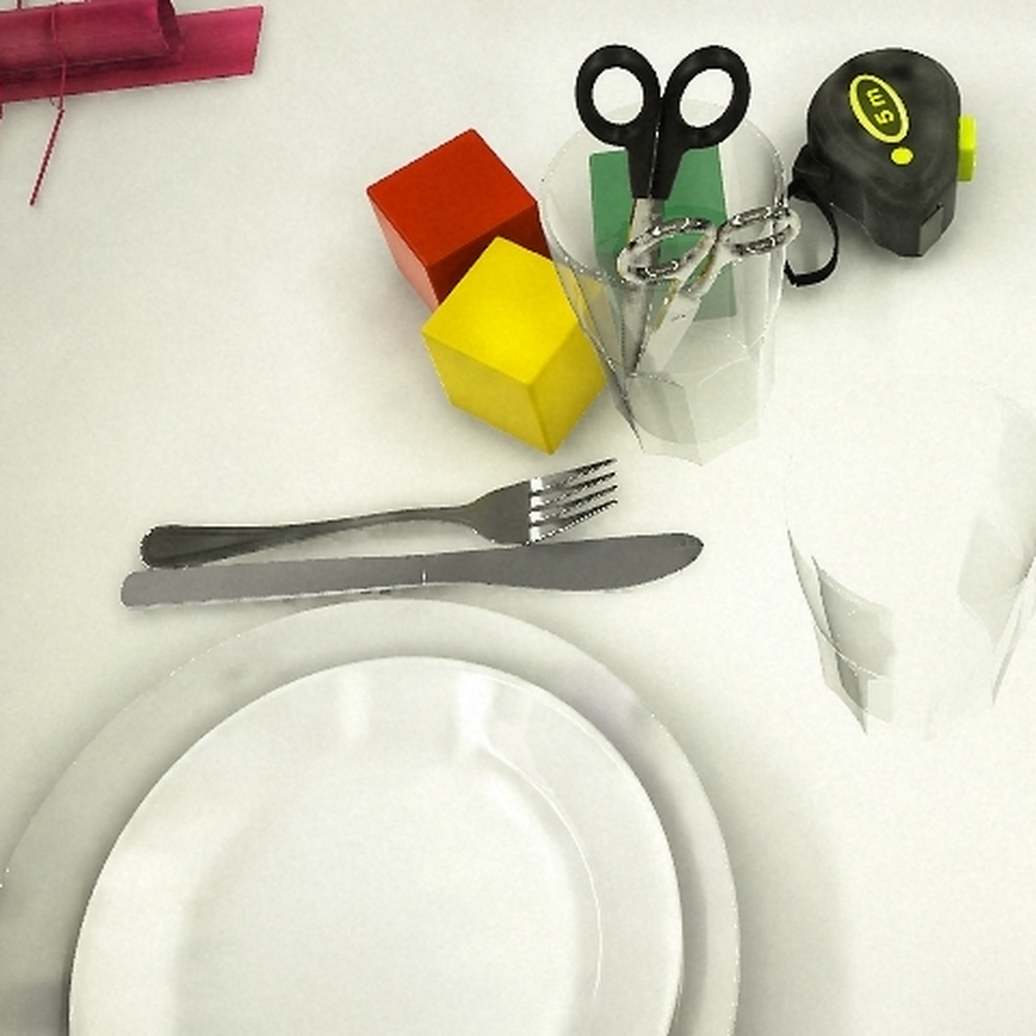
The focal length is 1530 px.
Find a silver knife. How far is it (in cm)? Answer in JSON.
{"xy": [590, 568], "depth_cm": 54.8}
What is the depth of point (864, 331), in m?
0.587
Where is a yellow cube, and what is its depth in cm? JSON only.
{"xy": [527, 350], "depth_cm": 53.9}
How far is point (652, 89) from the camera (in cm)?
46.8
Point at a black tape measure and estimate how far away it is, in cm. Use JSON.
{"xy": [881, 180], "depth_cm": 58.0}
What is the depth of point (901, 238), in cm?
58.8
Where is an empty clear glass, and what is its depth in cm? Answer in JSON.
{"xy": [916, 585], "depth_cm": 52.3}
